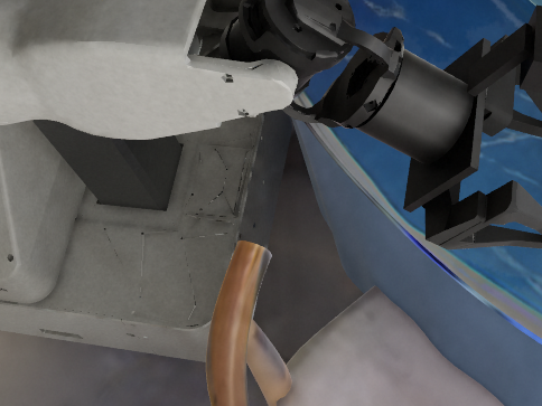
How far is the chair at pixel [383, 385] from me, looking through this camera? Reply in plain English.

I'd estimate 3.5 ft.

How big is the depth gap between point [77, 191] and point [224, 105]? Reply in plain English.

by 3.0 ft

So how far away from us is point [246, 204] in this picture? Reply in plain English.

4.6 ft or so.

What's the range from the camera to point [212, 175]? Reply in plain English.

I'd estimate 4.7 ft.

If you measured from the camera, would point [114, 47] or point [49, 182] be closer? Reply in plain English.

That's point [114, 47].

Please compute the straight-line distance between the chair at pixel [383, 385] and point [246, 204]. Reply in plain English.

About 1.4 ft.

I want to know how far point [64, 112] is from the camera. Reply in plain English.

The camera is 1.9 ft from point [64, 112].

